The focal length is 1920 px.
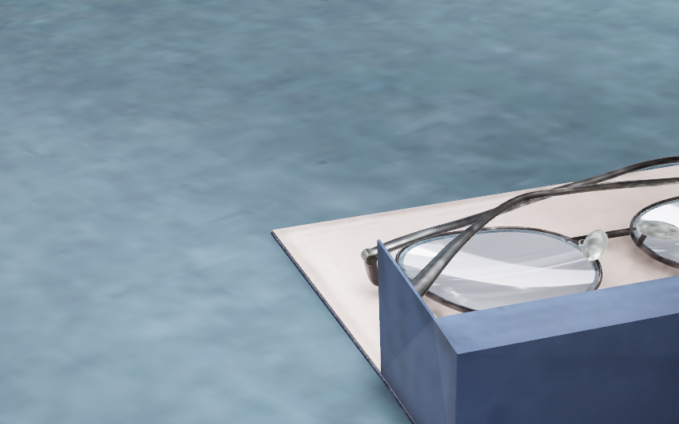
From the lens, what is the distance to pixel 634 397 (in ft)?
1.393

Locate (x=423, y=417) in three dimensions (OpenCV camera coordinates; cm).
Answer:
(1.9, 4.7, 43.3)

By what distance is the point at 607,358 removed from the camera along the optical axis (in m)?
0.418

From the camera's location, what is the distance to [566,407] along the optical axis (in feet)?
1.376

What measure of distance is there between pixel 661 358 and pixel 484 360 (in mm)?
43

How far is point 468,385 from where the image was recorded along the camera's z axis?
408 millimetres

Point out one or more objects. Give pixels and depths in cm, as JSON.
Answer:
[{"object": "wire rimmed glasses", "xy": [568, 267], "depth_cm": 50.5}]

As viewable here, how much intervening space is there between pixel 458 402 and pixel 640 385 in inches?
1.71

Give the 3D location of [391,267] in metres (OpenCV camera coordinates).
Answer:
(0.012, 0.013, 0.438)

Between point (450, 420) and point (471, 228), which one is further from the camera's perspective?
point (471, 228)

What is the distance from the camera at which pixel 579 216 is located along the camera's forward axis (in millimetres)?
539

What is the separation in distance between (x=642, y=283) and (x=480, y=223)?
70 mm

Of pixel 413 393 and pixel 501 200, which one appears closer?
pixel 413 393

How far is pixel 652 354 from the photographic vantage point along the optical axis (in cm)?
42.2

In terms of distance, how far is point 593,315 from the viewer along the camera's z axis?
0.419 meters

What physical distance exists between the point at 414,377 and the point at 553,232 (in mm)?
99

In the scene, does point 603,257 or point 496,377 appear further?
point 603,257

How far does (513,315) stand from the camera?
420mm
